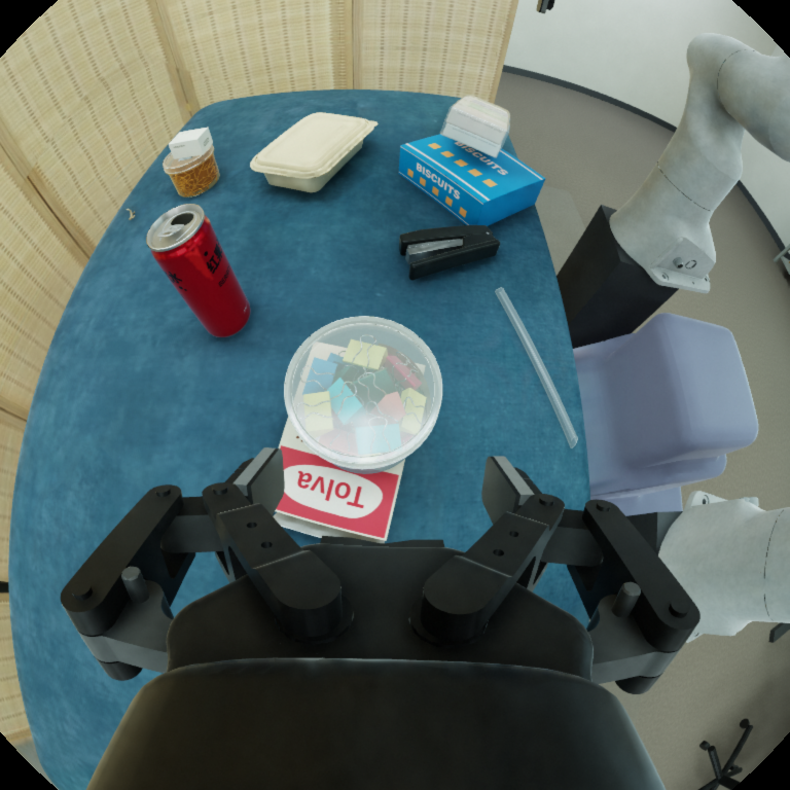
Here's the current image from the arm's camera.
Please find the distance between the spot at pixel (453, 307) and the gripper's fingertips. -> 0.27m
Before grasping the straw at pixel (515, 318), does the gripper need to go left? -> no
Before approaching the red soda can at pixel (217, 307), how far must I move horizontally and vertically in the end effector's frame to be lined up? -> 0.16m to the left / 0.08m up
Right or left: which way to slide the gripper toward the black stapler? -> right
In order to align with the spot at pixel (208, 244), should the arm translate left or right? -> left
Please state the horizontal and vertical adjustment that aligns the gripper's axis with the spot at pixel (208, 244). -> 0.15m to the left / 0.13m up
